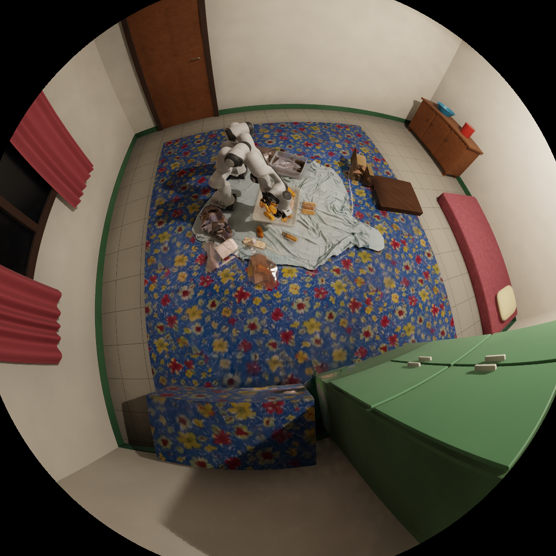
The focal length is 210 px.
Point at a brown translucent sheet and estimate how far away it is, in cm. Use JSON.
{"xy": [265, 272], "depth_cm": 159.0}
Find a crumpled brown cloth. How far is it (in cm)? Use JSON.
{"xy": [208, 222], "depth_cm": 162.3}
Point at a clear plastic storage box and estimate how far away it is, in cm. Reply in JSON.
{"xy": [284, 154], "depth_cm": 192.8}
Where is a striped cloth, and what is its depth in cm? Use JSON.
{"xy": [335, 231], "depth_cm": 176.5}
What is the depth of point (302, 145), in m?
2.120
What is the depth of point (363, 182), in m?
1.994
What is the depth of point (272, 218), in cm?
175.2
